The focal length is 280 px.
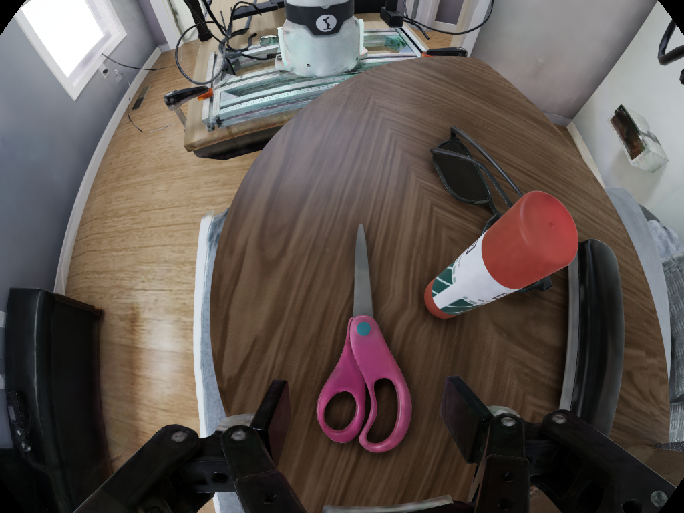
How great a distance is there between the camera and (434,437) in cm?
13.7

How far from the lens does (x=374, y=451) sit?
5.09 inches

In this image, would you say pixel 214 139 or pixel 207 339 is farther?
pixel 207 339

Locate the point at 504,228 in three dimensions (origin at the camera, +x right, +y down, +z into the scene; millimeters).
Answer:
(51, -9, 77)

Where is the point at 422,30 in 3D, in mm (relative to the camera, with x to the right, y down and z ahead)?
(190, -535, 493)

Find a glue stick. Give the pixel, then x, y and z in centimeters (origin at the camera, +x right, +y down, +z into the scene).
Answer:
(458, 284), at (5.1, 1.2, 11.5)

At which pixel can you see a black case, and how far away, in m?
(590, 382), 0.115 m

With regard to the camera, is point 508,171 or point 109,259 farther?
point 109,259

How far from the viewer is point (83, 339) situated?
90.1cm

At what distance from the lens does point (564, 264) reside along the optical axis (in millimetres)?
64

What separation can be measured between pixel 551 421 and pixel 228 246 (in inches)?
7.69

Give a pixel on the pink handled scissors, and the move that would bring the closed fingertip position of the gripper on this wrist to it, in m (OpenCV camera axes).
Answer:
(354, 361), offset (-0.004, -0.005, 0.027)

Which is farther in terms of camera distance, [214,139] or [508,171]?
[214,139]

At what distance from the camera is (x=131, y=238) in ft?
3.946

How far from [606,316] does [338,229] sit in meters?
0.199

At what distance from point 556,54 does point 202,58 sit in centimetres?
182.9

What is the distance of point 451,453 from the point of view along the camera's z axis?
133 mm

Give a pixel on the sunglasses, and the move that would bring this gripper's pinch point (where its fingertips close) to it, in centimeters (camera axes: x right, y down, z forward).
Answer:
[459,181], offset (7.8, -12.1, 7.6)

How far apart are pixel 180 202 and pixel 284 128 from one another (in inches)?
52.09

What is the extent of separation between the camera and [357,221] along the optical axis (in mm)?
185

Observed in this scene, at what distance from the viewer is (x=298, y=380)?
0.493 feet
